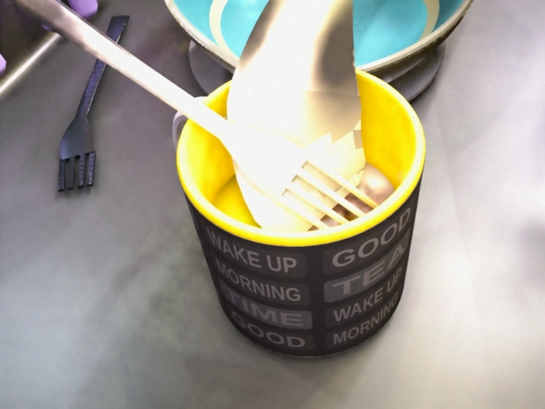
Let me know the depth of the spot at pixel (344, 252). Use a full sentence.
The camera is separated from the spot at pixel (344, 252) by 19.3 cm.
I want the depth gap: how far behind the spot at pixel (281, 229) is the fork @ (82, 143)? Use a full sentence.
Measured from the camera, the fork @ (82, 143) sits behind the spot at pixel (281, 229) by 11.5 cm.
Tell me the distance between the camera and the spot at pixel (298, 58). Use a full sentence.
The camera sees the spot at pixel (298, 58) at a depth of 22.6 cm.
